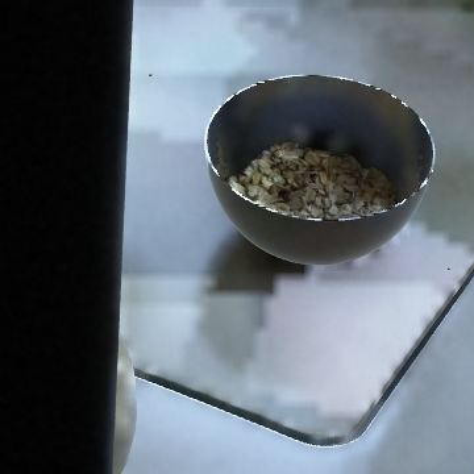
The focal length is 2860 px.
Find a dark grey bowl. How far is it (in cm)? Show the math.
Position in the image: (368, 113)
Edge pixels: (208, 170), (433, 170)
Span in pixels = 433 − 208 = 225 px
True span ≈ 12.2 cm
Distance = focal length × true span / span in pixels = 2860 × 12.2 / 225 = 155.1 cm
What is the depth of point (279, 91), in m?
1.536
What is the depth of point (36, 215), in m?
0.579
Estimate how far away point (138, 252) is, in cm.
150.7
